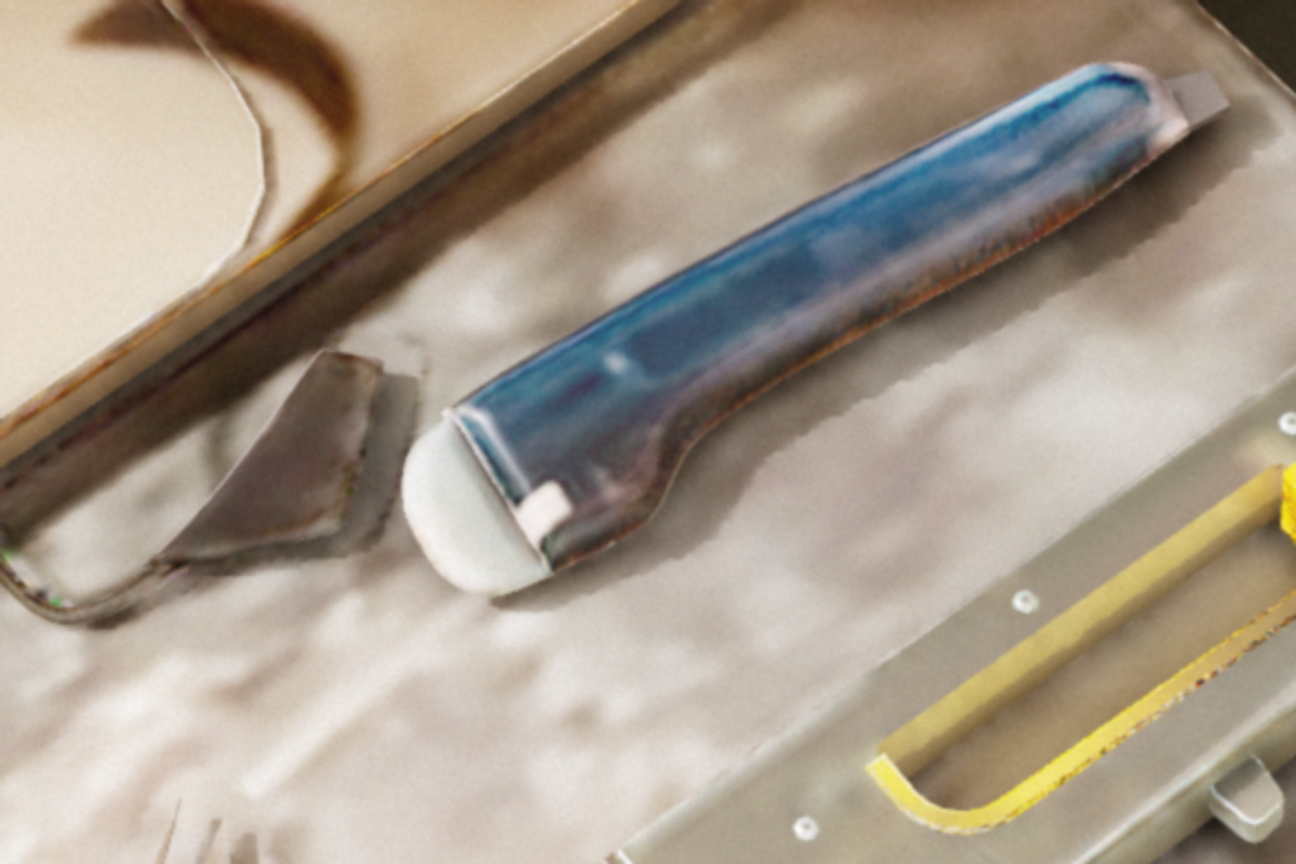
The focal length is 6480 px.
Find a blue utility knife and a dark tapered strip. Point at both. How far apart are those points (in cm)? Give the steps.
Blue utility knife: pixel (488, 504), depth ≈ 102.2 cm
Dark tapered strip: pixel (300, 453), depth ≈ 102.9 cm
Offset across the image ≈ 3.1 cm
Depth offset = 102.9 - 102.2 = 0.7 cm
Distance = sqrt(offset across the image^2 + depth offset^2) = sqrt(3.1^2 + 0.7^2) = 3.2 cm
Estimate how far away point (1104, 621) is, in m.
1.020
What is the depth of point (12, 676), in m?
1.020
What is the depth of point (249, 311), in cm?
104.4
